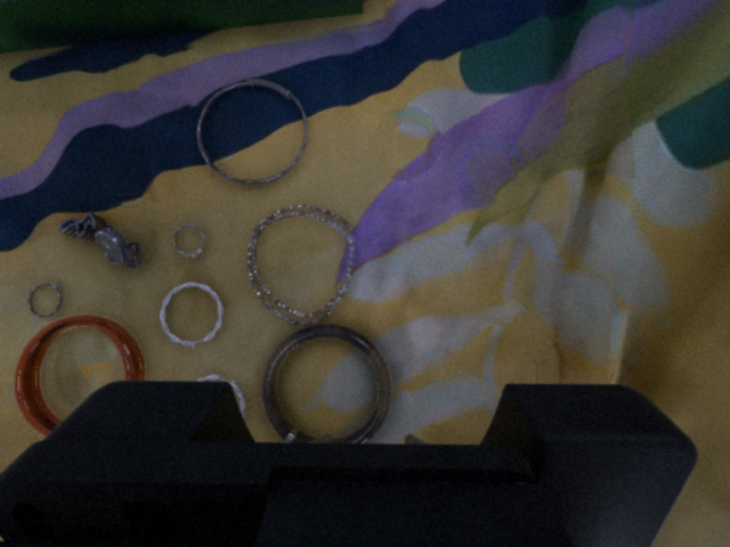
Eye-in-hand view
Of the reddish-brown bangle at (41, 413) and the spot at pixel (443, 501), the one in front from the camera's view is the spot at pixel (443, 501).
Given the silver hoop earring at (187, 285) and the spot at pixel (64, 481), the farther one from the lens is the silver hoop earring at (187, 285).
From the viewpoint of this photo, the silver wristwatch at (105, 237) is 19 cm away.
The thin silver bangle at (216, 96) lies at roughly 21 cm from the camera.
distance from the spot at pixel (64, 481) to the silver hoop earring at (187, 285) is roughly 19 cm
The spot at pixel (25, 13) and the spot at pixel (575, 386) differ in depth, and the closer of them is the spot at pixel (575, 386).
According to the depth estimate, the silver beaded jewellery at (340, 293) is 21 cm from the camera.
